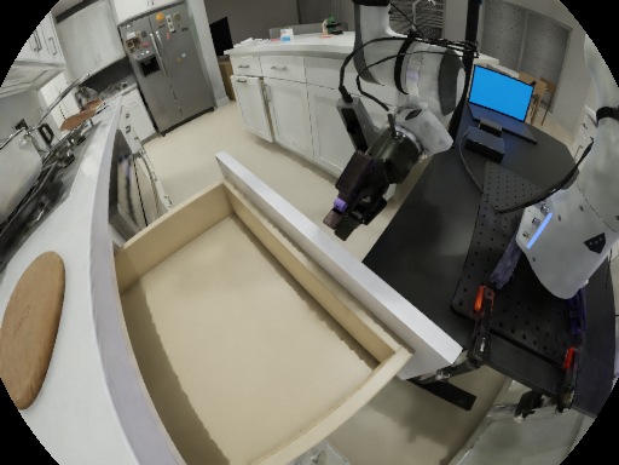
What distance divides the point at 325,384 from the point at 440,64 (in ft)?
1.382

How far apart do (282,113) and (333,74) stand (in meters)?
0.654

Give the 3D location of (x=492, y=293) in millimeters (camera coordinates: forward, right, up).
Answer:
(256, 261, -87)

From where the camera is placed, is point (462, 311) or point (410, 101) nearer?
point (462, 311)

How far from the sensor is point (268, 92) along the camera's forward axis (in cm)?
149.4

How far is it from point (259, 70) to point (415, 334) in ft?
5.974

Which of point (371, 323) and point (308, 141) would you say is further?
point (308, 141)

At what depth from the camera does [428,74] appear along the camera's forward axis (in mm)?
234

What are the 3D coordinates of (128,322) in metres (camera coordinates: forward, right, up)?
(0.293, -0.304, -0.151)

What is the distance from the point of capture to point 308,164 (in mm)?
1809

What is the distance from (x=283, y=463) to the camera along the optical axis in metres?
0.129

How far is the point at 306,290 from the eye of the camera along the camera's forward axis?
316 mm

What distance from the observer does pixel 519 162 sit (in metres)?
0.494

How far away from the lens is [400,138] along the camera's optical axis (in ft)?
1.002

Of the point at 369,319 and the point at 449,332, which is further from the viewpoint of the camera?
the point at 449,332

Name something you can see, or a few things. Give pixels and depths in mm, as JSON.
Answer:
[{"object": "brown oval board", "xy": [53, 291], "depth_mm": 116}, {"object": "laptop", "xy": [508, 102], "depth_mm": 656}]

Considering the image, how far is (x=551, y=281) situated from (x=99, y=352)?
51.1cm

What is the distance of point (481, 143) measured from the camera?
496mm
